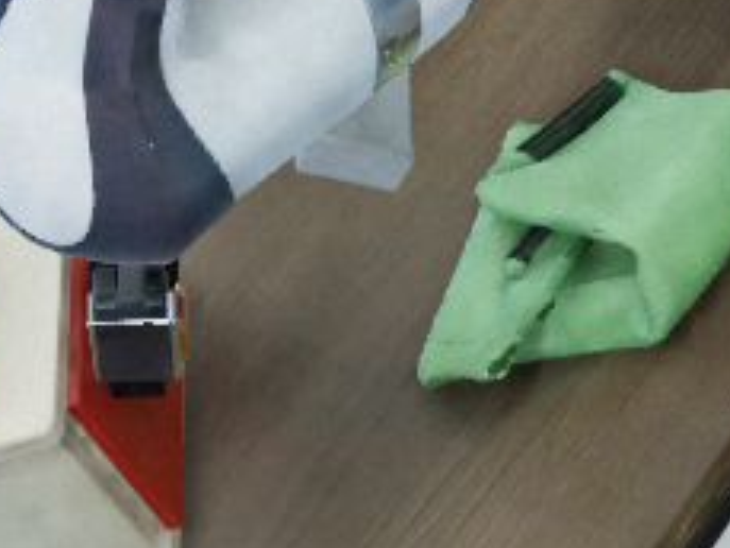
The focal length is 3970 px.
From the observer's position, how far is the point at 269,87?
1.226m

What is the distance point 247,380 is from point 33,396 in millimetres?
136

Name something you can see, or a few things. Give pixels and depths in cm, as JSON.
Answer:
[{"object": "green cloth", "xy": [661, 180], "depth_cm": 151.1}]

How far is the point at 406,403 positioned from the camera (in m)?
1.553

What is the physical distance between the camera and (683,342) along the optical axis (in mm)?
1512

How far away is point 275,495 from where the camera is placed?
155.4 centimetres

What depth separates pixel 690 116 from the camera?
5.047 feet

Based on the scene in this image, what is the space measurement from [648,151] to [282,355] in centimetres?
17.5

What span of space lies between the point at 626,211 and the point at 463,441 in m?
0.110

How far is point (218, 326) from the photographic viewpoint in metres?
1.620

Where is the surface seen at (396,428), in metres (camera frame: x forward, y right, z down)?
(1.548, 0.012, 0.060)

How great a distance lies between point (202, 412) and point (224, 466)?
0.104 feet

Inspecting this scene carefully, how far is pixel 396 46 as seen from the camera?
1.265 meters

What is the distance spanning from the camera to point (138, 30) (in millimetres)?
1168

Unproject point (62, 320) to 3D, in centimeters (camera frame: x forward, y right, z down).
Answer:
(150.5, -11.5, 1.8)
